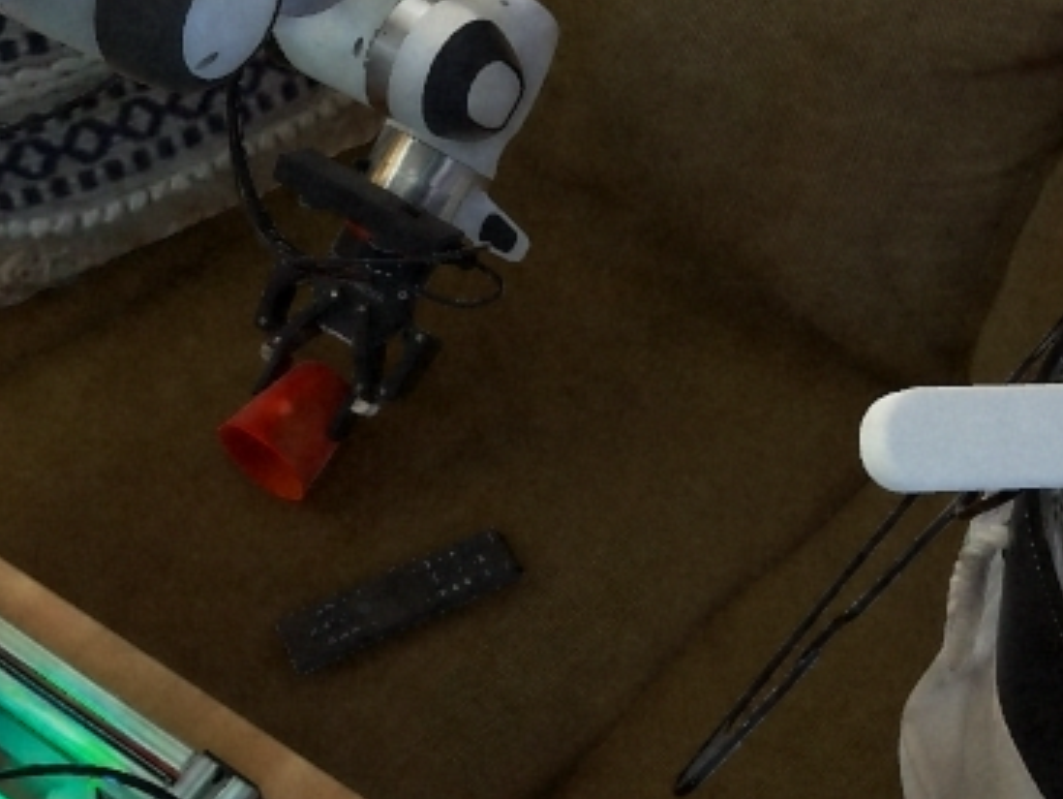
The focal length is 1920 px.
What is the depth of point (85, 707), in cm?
104.9
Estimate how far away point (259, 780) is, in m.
1.07
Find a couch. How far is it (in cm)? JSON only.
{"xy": [750, 74], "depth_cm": 141.9}
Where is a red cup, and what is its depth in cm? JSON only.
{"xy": [300, 416], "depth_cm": 139.1}
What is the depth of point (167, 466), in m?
1.45
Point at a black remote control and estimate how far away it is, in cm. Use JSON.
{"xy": [451, 570], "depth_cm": 139.8}
